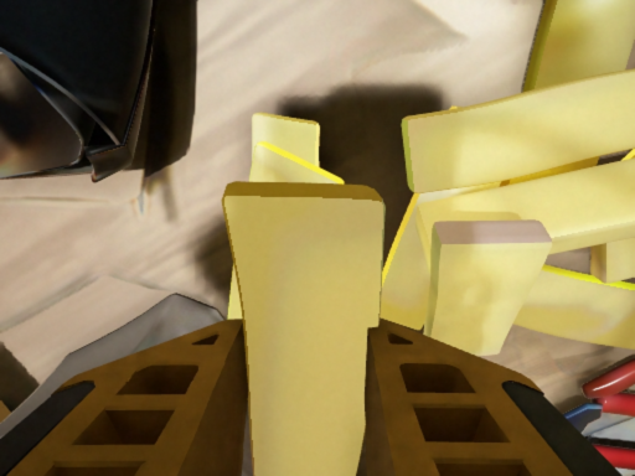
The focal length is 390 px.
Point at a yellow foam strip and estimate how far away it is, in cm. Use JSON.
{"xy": [475, 265], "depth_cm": 11.1}
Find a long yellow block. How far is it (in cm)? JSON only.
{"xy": [309, 296], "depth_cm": 8.1}
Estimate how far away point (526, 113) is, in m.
0.122
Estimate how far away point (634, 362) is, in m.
0.180
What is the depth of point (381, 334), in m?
0.081
